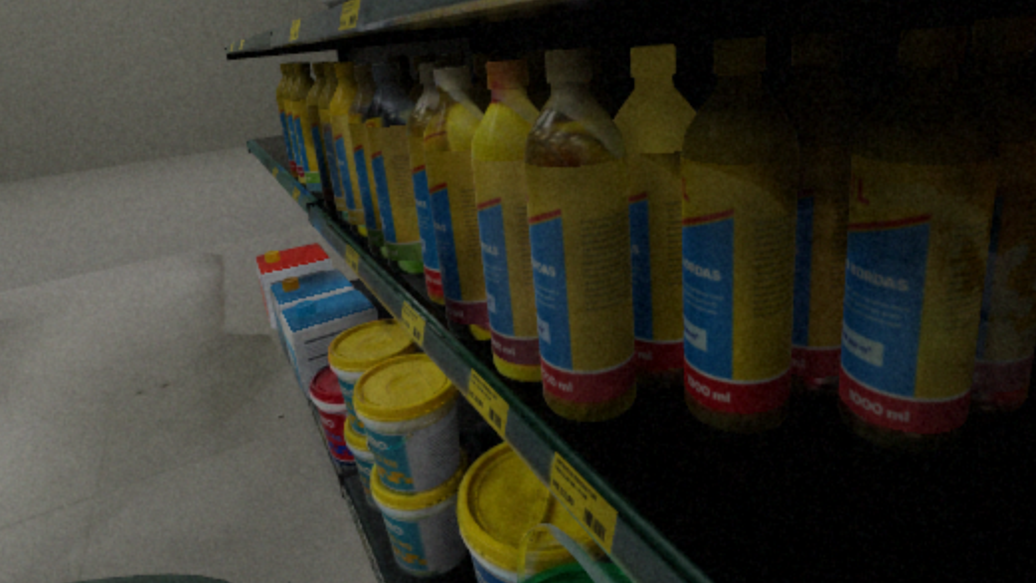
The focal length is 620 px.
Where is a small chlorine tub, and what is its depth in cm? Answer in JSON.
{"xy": [424, 402], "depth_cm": 106.4}
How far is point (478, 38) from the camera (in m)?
1.401
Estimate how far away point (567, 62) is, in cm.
43.5
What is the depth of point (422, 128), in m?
0.673
